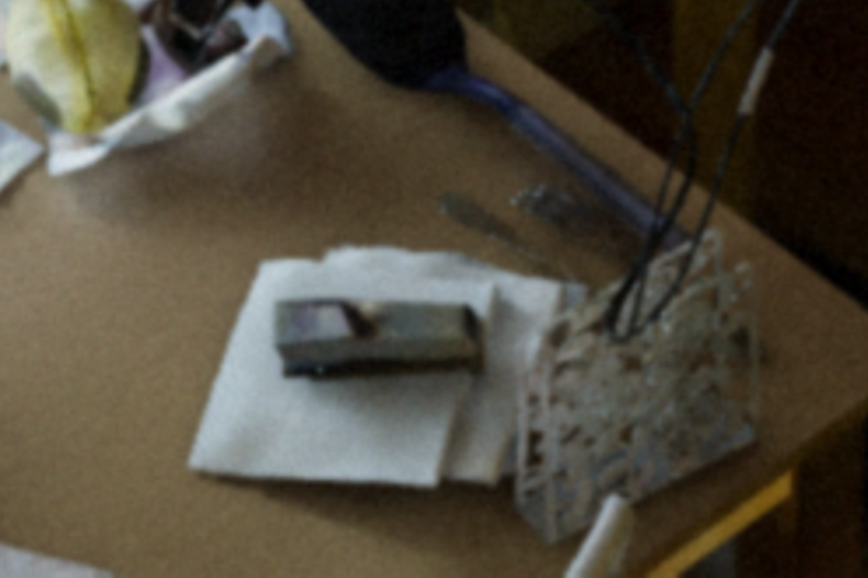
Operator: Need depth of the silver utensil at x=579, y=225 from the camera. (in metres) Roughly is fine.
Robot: 3.1 m
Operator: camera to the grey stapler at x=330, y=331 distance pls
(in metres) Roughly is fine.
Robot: 2.9 m
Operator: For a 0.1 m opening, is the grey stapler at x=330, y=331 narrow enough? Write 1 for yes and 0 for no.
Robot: 1
